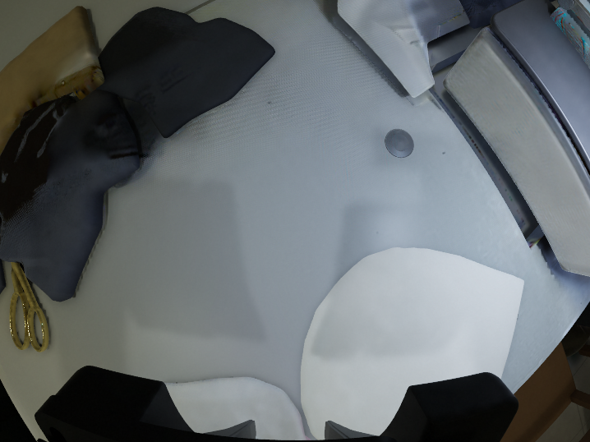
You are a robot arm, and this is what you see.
How far does the hand need to go straight ahead to be even with the dark cloth at (64, 156) (metres)? Just the number. 0.114
Relative to where the hand is now, is the dark cloth at (64, 156) left or right? left
What's the horizontal offset of the gold handled shears from the tool tip in this view (metres)? Just the number. Count left as positive. +0.256
What's the left-right and up-down distance between where the gripper is pointing and pixel (120, 39) (metres)? Just the number. Count left and down as positive. (+0.178, -0.262)
Camera view: pixel (434, 312) left or right of the gripper? right
Looking through the gripper camera, what's the vertical distance between the gripper's aim line and the dark cloth at (64, 156) (metres)? Just the number. Positive means down. -0.141
Is pixel (45, 217) left or right of the robot hand? left
Is the gripper going to be short of the gold handled shears even after moving 0.1 m in the direction it points? Reply YES or NO. NO
